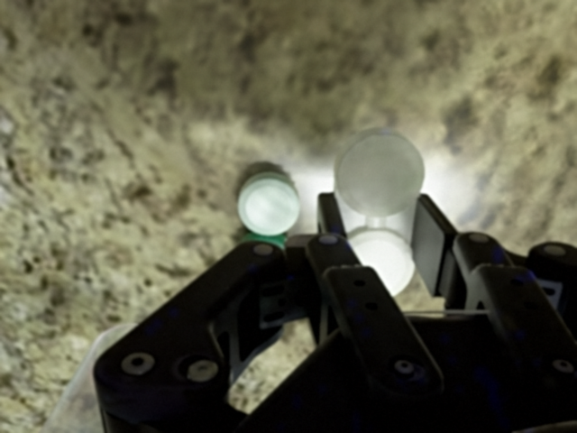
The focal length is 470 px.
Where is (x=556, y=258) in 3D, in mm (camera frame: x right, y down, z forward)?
(68, 11, 119)

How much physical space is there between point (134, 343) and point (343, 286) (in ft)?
0.139

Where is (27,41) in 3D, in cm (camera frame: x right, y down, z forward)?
(-11.7, -7.8, 21.1)

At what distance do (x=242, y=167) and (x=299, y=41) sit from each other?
0.065 metres

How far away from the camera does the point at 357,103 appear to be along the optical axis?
0.222 meters

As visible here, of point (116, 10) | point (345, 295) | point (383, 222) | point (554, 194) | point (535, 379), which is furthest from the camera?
point (554, 194)

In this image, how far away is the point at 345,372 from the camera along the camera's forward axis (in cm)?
8.5

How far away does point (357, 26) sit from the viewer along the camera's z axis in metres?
0.209

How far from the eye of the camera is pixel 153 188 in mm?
238

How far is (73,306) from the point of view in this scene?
0.265 m

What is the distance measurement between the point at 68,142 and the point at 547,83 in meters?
0.228

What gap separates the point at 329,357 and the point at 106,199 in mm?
186

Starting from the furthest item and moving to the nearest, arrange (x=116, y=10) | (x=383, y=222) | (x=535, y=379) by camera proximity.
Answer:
(x=116, y=10), (x=383, y=222), (x=535, y=379)

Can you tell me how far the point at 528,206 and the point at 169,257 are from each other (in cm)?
19.0

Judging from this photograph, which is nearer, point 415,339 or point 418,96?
point 415,339

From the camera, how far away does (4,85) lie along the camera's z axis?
21.8 centimetres

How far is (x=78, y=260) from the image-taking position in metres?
0.254

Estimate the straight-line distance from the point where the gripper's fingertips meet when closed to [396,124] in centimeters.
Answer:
7.1

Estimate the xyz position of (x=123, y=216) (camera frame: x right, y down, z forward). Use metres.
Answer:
(-0.086, 0.000, 0.244)

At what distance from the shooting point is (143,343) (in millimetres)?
89

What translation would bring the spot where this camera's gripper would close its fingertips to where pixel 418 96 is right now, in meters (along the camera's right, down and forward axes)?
(0.030, -0.057, 0.045)

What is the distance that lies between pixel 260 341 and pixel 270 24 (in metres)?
0.144

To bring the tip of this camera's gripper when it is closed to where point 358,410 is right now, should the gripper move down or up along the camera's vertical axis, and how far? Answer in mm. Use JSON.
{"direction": "down", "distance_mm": 31}

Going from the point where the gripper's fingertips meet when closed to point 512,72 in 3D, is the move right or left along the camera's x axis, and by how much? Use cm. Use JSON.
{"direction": "right", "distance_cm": 7.2}

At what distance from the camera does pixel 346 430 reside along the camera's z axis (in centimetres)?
7.3

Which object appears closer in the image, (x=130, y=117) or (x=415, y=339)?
(x=415, y=339)

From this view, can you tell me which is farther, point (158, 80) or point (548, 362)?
point (158, 80)
